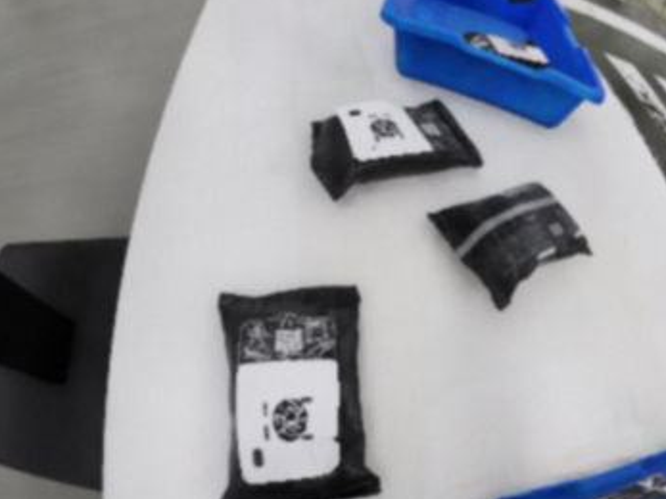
How far back from the lens is the black packet at (311, 329)? Report lengths in mm.
206
what is distance of pixel (309, 405) to the camera
Report lengths in mm.
180
Compute the depth of pixel (611, 110) in camera coordinates. Report lengths in mm.
404
